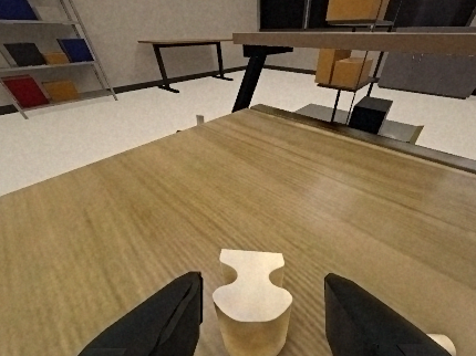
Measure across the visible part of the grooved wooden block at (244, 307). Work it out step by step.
Actual size ≈ 3.2 cm
Endpoints: (214, 305), (291, 311)
Apparent size = √((291 - 214)² + (311 - 305)²) = 77 px
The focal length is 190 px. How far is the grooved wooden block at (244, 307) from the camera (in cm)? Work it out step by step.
Depth = focal length × actual size / apparent size = 190 × 3.2 / 77 = 7.9 cm
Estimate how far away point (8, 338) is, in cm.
10.4
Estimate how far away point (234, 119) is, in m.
0.359
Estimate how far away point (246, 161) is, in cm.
24.4
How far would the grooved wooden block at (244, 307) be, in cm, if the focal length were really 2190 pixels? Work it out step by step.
Depth = focal length × actual size / apparent size = 2190 × 3.2 / 77 = 91.0 cm
